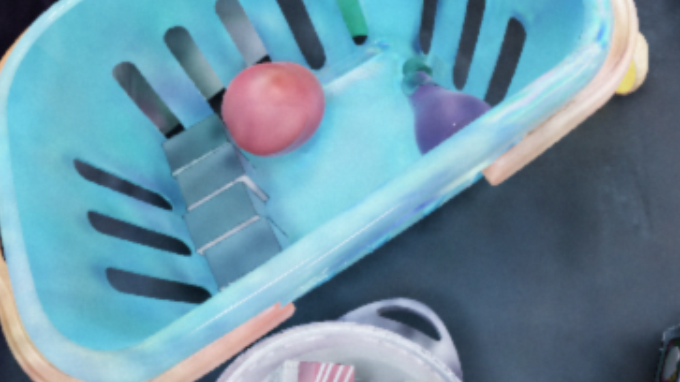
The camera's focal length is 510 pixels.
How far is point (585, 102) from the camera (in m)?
0.145
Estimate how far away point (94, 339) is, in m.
0.142
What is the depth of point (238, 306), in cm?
12.8
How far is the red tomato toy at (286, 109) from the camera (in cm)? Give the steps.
Actual size ~ 5.8 cm
Edges: (221, 109), (325, 109)
Size in the image = 325 - 221 = 104 px
Depth = focal length * actual size / size in the image = 510 * 5.8 / 104 = 28.4 cm
